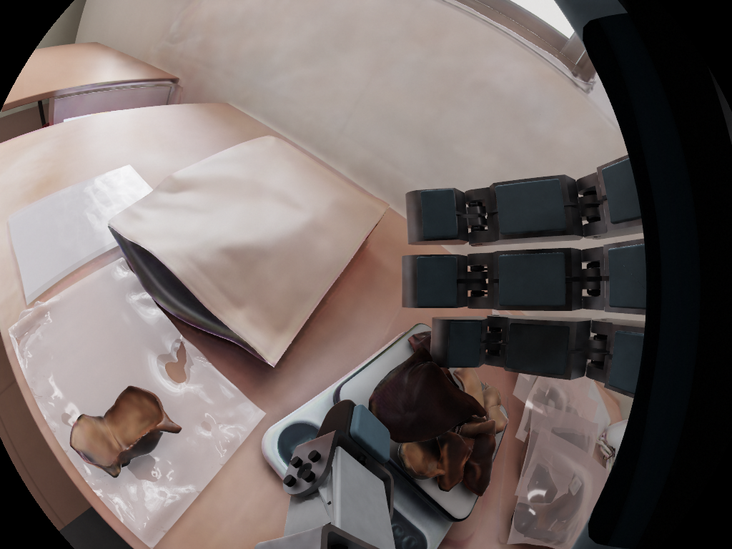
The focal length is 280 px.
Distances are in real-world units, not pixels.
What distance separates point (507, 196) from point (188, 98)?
2.791 feet

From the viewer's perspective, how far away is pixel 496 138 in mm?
368

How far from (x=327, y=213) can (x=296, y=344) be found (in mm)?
124

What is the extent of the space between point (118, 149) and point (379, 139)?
410 millimetres

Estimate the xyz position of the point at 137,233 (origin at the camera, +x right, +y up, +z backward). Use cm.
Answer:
(-16.2, 2.9, -14.7)

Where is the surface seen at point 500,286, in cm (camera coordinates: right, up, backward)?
(5.8, -0.5, -11.0)

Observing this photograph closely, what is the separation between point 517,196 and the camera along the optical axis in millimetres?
103

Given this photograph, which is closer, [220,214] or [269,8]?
[220,214]

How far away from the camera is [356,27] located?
0.354 m

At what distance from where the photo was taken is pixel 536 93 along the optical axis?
307 millimetres

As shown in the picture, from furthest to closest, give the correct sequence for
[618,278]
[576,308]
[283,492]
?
[283,492], [576,308], [618,278]

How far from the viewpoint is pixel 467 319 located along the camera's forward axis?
13.0 cm

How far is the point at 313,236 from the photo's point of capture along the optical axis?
21.9 cm

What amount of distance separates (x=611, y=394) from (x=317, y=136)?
90.9 cm

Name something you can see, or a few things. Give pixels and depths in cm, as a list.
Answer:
- beige pouch (246,259): 17.3 cm
- empty plastic bag (111,246): 15.3 cm

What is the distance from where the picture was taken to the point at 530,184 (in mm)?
99

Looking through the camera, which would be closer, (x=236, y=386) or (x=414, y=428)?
(x=414, y=428)

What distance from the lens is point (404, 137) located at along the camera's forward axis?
42.5 centimetres
